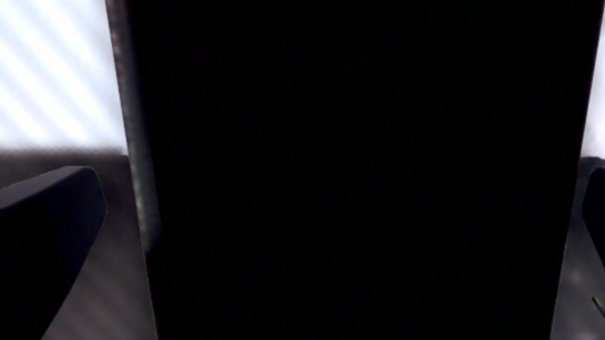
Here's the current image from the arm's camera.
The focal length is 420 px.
Input: Along the line the hand is pointing, how far ahead of the fingertips does the point at (36, 54) lie (cm)?
Output: 1.2 centimetres
Input: depth from camera for the point at (67, 155)
[cm]
Output: 8.3 centimetres
Input: The point at (36, 54), relative to the gripper: left side or right side?
Output: Left
Input: From the hand camera, give the point at (36, 54)'s vertical offset from the gripper centerline. [cm]
Output: 2.2 centimetres up
Input: how much do we translate the arm in the plane at right angles to the fingers to target the point at (67, 155)
[cm]
Output: 5.4 centimetres left, 0.3 centimetres up
